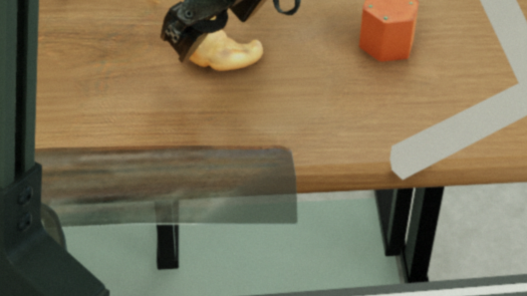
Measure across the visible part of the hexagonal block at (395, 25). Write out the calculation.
Physical size ~ 4.0 cm
Endpoints: (361, 20), (415, 28)
Size in the image = sqrt((415 - 361)**2 + (28 - 20)**2) = 55 px
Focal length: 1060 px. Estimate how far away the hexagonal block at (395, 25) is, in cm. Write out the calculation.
Distance = focal length * physical size / size in the image = 1060 * 4.0 / 55 = 77.1 cm
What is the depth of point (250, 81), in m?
0.78
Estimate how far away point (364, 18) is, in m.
0.79
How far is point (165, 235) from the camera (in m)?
1.41
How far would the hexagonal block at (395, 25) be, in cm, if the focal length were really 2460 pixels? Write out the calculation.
Distance = focal length * physical size / size in the image = 2460 * 4.0 / 55 = 178.9 cm
